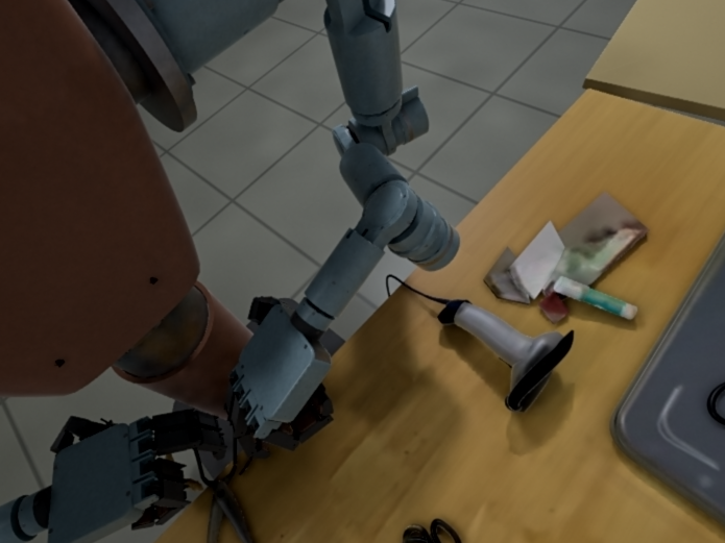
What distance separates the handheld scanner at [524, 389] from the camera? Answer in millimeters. 483 mm.
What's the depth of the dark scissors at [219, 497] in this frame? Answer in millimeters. 511 mm.
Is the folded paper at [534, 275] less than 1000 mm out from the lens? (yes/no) Yes.
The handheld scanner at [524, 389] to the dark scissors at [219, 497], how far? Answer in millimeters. 411 mm.
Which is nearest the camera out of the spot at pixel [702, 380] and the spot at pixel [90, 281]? The spot at pixel [90, 281].
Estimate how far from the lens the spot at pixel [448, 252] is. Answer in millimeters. 450 mm.
